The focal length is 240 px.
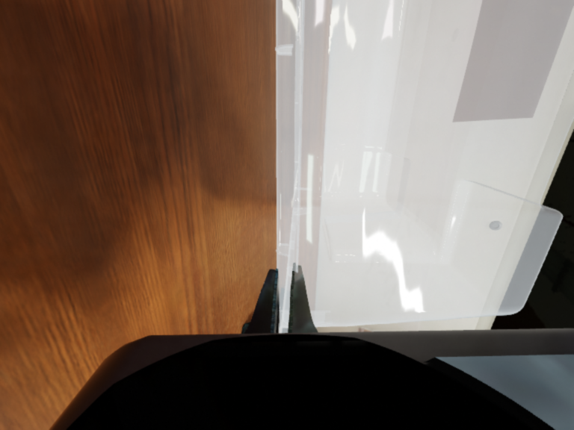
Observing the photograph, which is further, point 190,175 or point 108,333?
point 190,175

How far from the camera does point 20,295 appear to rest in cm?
10.2

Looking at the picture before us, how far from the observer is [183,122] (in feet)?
0.546

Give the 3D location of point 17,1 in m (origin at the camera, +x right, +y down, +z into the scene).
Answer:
(-0.099, -0.079, 0.089)

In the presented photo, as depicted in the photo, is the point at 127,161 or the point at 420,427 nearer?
the point at 420,427

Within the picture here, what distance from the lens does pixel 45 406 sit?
116mm

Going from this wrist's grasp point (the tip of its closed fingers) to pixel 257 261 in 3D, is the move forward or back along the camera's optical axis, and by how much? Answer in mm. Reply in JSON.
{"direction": "forward", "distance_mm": 183}

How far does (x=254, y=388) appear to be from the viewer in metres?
0.017

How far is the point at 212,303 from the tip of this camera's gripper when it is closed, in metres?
0.139

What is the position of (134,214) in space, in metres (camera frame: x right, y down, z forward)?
(-0.091, 0.000, 0.143)

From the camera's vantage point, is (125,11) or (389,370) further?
(125,11)

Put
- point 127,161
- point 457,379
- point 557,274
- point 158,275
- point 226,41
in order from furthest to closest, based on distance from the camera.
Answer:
point 557,274 → point 226,41 → point 158,275 → point 127,161 → point 457,379

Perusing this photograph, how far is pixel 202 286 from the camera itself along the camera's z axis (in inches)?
8.33

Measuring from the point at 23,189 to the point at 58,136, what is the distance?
0.026 metres

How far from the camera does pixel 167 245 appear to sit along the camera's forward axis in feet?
0.554

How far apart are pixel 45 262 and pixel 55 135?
0.056 metres

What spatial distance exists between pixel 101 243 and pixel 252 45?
0.212m

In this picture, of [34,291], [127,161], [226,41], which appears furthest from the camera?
[226,41]

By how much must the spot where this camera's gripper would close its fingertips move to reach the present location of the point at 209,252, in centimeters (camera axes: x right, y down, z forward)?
(-6.7, 0.3, 9.4)

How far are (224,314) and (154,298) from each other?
0.100 meters

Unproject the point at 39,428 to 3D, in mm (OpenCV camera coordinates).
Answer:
(-118, 102, 115)

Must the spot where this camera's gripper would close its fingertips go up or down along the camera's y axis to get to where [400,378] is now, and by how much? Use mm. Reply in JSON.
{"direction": "up", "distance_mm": 19}

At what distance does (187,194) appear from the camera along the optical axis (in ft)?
0.590

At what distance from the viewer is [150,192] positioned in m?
0.151

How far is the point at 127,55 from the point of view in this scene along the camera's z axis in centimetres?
12.7

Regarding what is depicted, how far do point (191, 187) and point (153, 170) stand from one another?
1.34 inches

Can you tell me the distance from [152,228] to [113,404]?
0.156 meters
